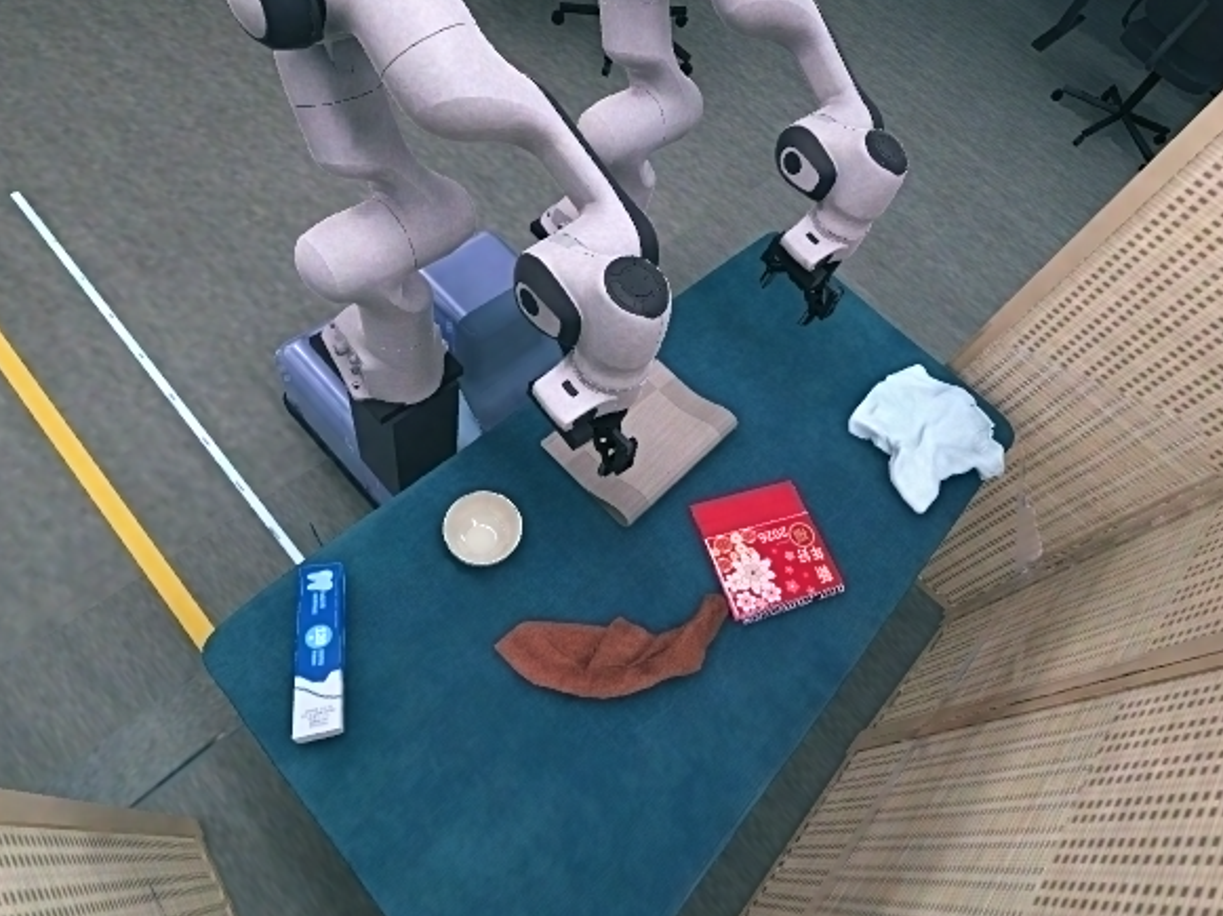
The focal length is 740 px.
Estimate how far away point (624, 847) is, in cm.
99.6
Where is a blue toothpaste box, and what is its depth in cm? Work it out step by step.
Pixel: (325, 613)
Opposite edges: (317, 739), (321, 564)
Apparent size = √((321 - 317)² + (739 - 564)²) = 175 px
True size ≈ 22.7 cm
Depth = focal length × true size / apparent size = 740 × 22.7 / 175 = 96.0 cm
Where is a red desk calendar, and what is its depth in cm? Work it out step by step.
Pixel: (769, 571)
Opposite edges: (745, 493), (789, 604)
Apparent size = √((789 - 745)² + (604 - 493)²) = 119 px
True size ≈ 20.5 cm
Depth = focal length × true size / apparent size = 740 × 20.5 / 119 = 127.5 cm
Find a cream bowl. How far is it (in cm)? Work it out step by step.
Pixel: (495, 538)
Opposite edges: (444, 528), (521, 528)
Apparent size = 521 - 444 = 77 px
True size ≈ 11.7 cm
Depth = focal length × true size / apparent size = 740 × 11.7 / 77 = 112.4 cm
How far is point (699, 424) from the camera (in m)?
1.349
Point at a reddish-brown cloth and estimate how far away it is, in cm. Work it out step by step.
Pixel: (569, 658)
Opposite edges: (513, 667), (713, 637)
Apparent size = √((713 - 513)² + (667 - 637)²) = 202 px
True size ≈ 31.1 cm
Depth = focal length × true size / apparent size = 740 × 31.1 / 202 = 113.9 cm
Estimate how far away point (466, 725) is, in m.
1.029
